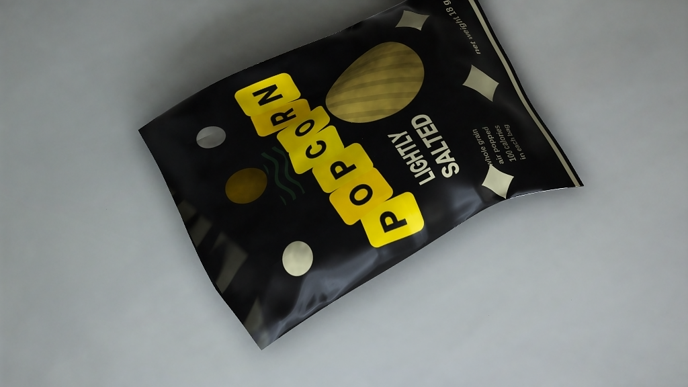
How far from the surface at (499, 41) is the black packet @ (434, 134)? In cm, please. Use a full sentence. -> The distance from the black packet @ (434, 134) to the surface at (499, 41) is 8.1 cm.
Give me the depth of the black packet @ (434, 134). In cm, please. Use a full sentence. -> The range from the camera to the black packet @ (434, 134) is 48.7 cm.
How much is the distance from the surface at (435, 302) to the surface at (445, 130)? In cm, please. Use a full sentence. -> The actual distance between the surface at (435, 302) and the surface at (445, 130) is close to 7.9 cm.
If you stretched a string from the surface at (62, 362) straight to the surface at (406, 355), how long would it be? In cm, please. Use a full sentence. -> The estimated distance from the surface at (406, 355) to the surface at (62, 362) is 15.4 cm.
Let me know the depth of the surface at (62, 362). In cm, please. Use a full sentence. -> The distance between the lens and the surface at (62, 362) is 51.2 cm.
